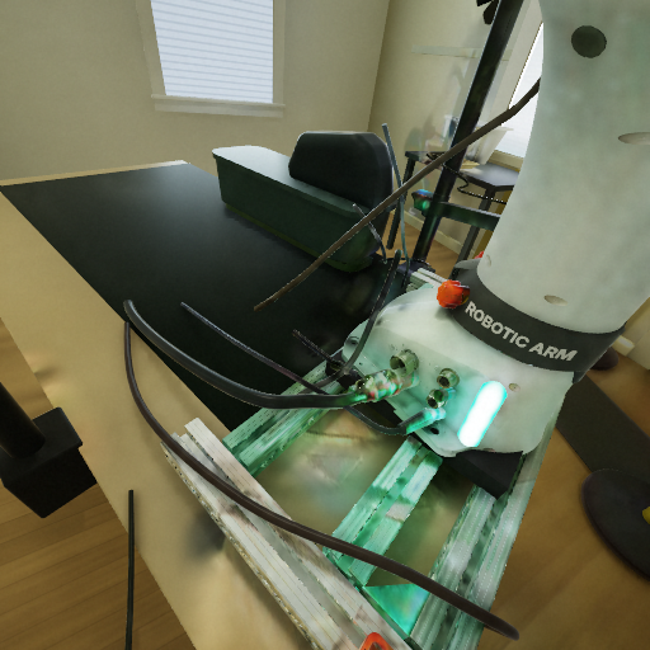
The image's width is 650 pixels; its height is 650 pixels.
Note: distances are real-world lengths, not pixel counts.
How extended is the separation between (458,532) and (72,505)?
114.6 cm

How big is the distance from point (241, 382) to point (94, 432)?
15.3 centimetres

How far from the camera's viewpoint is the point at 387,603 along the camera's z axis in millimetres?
218

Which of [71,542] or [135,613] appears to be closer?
[135,613]

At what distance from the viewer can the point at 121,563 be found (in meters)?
0.853

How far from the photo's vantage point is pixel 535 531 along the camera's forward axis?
103.1 centimetres

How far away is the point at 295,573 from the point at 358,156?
0.531 m

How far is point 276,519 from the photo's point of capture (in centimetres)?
23.3

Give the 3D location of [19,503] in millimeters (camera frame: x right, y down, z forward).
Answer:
(-885, 517, 931)

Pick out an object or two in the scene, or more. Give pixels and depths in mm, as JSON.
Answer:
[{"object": "black case", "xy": [340, 163], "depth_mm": 536}]

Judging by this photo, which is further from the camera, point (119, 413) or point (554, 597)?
point (554, 597)

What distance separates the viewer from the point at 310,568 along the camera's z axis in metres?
0.228

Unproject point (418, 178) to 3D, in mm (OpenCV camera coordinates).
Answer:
(88, -138, 303)

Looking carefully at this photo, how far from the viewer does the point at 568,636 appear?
83.9 centimetres

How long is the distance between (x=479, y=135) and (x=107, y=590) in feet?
3.932

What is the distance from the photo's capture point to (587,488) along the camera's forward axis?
1.130m

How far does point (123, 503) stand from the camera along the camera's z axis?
28.0 cm

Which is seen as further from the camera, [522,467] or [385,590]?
[522,467]
